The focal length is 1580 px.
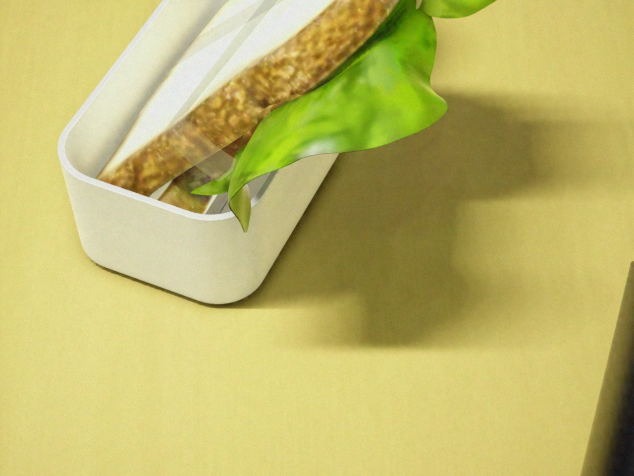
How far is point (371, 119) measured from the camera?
46.0cm

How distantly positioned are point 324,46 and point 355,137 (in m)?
0.030

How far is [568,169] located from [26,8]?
9.09 inches

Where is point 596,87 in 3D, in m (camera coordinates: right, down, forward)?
(0.109, -0.059, 0.615)

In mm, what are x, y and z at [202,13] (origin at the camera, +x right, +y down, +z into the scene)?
(-44, -86, 605)

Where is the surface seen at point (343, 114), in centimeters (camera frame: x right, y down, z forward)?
(0.8, -3.6, 46.0)

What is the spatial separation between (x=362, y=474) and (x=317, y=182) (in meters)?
0.120

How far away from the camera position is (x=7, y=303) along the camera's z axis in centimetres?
54.7

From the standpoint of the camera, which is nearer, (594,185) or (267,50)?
(267,50)

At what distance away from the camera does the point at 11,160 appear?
1.938ft

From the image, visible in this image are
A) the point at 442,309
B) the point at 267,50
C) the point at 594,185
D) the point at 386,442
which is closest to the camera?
the point at 267,50

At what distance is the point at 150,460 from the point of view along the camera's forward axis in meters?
0.506

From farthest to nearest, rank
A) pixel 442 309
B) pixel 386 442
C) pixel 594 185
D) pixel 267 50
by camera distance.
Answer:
pixel 594 185
pixel 442 309
pixel 386 442
pixel 267 50

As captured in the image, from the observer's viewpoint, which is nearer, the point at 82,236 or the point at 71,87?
the point at 82,236

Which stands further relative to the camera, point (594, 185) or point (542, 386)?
point (594, 185)

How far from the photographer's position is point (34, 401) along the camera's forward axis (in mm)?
521

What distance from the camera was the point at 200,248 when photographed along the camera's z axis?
20.44 inches

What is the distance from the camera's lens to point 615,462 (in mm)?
90

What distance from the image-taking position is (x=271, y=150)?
0.463 metres

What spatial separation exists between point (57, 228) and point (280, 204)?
88 millimetres

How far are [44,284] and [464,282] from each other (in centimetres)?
14.7

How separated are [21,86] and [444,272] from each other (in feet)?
0.609

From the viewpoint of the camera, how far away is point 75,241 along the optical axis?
0.565 m
